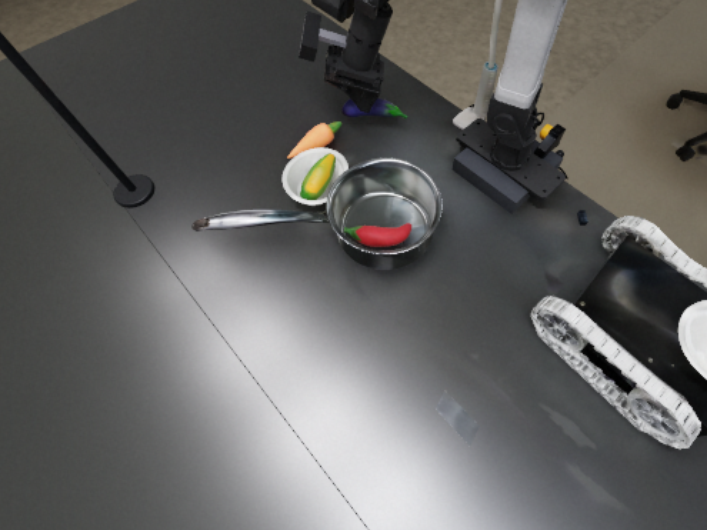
Query: farther from camera: the silver pan at pixel 404,182 or the black tracked vehicle at pixel 650,305?
Result: My answer is the silver pan.
Query: Tell which is farther away: the surface at 273,489 or the surface at 529,263.
Result: The surface at 529,263 is farther.
Query: Ranking the surface at 179,157 and the surface at 129,373 by distance from the camera, which comes out farther?
Result: It's the surface at 179,157.
